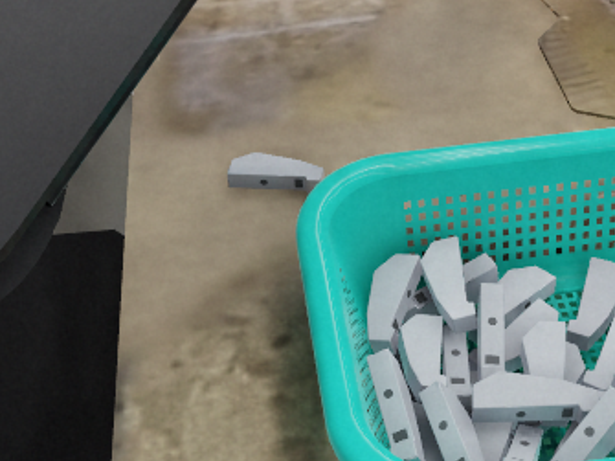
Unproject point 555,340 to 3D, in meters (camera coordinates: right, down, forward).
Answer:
(0.089, 0.039, 0.426)

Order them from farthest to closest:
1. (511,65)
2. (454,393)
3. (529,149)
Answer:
(511,65)
(529,149)
(454,393)

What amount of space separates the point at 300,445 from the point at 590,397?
102 mm

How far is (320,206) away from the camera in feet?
1.412

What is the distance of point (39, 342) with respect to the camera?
1.103 m

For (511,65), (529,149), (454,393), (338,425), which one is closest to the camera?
(338,425)

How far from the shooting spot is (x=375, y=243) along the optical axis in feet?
1.499

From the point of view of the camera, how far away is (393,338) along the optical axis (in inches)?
16.99

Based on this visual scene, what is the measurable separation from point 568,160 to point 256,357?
5.53 inches

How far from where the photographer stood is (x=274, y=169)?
519 millimetres

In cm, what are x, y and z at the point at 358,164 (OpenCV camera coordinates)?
(1.9, -2.5, 44.7)

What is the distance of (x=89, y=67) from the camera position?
31.0 centimetres

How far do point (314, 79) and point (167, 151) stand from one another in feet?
0.279

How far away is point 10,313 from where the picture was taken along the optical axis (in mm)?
1132

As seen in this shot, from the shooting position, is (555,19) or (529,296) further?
(555,19)

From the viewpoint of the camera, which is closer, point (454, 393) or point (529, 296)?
point (454, 393)

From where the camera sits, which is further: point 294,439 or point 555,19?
point 555,19

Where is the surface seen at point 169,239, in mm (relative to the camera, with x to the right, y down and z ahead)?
(-58, 4, 503)

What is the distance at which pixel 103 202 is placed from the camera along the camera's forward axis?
1.611m

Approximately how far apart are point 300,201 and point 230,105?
78mm

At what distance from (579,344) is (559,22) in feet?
0.720

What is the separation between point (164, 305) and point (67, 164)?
6.82 inches

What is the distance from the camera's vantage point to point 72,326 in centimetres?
111.6
